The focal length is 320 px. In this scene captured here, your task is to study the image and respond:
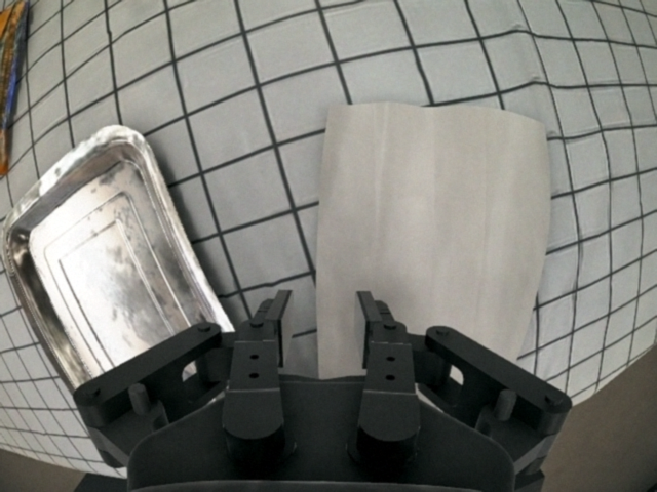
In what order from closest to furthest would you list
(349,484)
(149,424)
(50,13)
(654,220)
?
(349,484), (149,424), (50,13), (654,220)

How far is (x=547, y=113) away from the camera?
167 mm

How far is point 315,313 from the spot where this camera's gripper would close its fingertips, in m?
0.046

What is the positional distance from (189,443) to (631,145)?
32.4 centimetres

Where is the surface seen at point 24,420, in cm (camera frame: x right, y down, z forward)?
(-39.2, 22.5, 23.4)

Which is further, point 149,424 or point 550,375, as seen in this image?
point 550,375

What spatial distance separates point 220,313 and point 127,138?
4.59 inches

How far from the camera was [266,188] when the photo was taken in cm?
17.9

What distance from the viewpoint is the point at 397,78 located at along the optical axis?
0.166 metres

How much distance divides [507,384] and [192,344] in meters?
0.095

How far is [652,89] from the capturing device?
0.157 meters

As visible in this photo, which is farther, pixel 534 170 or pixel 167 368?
pixel 534 170

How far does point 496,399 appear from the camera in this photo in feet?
0.245

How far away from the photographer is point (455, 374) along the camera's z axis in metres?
0.204

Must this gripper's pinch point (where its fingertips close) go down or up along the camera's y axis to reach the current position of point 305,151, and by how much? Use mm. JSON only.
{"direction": "up", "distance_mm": 86}

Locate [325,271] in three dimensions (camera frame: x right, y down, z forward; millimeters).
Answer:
(-2, 15, 187)

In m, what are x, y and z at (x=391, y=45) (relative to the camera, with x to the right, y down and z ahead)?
(0.037, -0.118, 0.161)

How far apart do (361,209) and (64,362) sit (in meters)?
0.268

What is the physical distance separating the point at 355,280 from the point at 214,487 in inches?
6.62

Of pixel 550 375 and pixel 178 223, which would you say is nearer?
pixel 178 223

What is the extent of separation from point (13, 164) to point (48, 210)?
0.232ft

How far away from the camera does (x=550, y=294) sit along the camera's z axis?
194mm

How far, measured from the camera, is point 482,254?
186 millimetres

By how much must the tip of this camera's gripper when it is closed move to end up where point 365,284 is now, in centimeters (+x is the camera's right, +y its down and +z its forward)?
(2.5, -1.0, 4.0)

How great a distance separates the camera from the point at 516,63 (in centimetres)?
16.1

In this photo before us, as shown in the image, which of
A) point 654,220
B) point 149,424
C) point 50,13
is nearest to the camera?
point 149,424

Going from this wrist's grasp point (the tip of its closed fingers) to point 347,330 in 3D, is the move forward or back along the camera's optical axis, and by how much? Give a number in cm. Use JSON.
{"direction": "forward", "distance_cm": 4.4}
